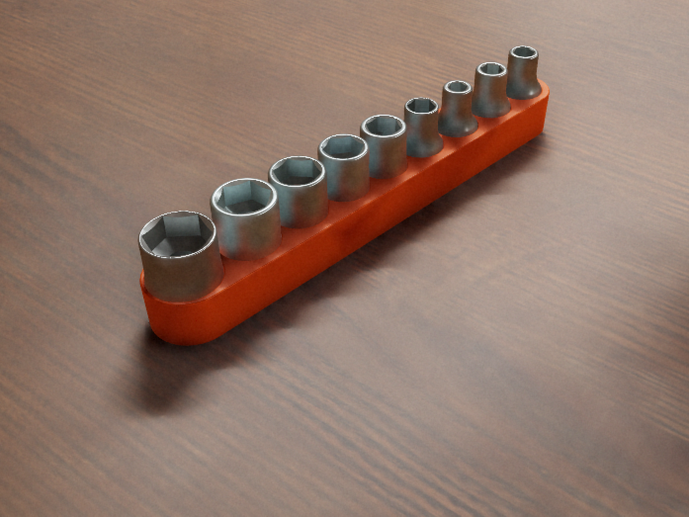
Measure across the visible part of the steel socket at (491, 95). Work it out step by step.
Actual size ≈ 1.4 cm
Opposite edges: (491, 62), (491, 117)
Size in pixels = 117 - 62 = 55 px
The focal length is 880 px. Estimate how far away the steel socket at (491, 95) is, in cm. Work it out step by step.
Depth = focal length · actual size / size in pixels = 880 · 1.4 / 55 = 22.4 cm
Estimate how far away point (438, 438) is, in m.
0.159
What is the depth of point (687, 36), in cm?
28.1
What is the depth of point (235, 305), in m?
0.179
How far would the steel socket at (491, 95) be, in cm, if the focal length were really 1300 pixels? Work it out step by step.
Depth = focal length · actual size / size in pixels = 1300 · 1.4 / 55 = 33.1 cm
